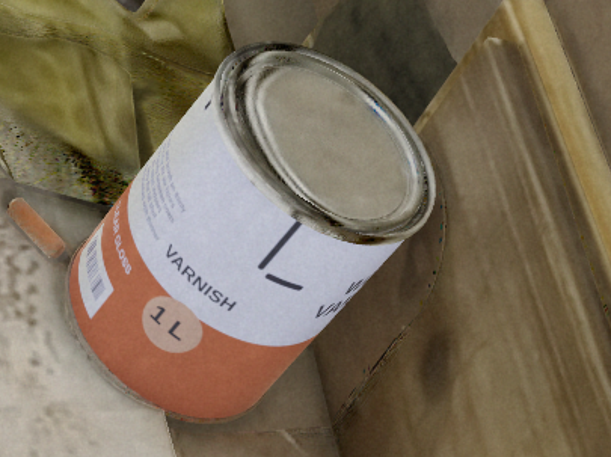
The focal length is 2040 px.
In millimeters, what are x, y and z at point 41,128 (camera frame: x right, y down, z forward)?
(-117, -44, 901)

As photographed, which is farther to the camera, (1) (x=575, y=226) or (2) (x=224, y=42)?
(2) (x=224, y=42)

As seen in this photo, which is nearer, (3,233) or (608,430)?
(608,430)

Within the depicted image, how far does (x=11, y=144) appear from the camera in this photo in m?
0.91

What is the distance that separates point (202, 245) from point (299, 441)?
0.13 meters

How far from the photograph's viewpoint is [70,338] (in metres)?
0.90

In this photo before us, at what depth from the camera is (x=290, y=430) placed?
93.3 cm

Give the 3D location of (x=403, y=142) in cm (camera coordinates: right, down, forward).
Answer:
(4.3, -3.7, 89.0)

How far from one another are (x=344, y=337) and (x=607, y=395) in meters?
0.21

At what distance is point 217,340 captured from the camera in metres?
0.87

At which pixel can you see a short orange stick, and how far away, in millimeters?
(50, 249), 919 millimeters

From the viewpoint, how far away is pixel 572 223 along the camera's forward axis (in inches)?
32.17

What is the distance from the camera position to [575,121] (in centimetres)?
85.8

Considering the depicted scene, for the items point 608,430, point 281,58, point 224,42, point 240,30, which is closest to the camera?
point 608,430

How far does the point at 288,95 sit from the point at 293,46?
0.03m

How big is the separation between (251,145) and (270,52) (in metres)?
0.06

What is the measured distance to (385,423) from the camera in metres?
0.90

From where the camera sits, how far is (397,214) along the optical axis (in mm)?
858
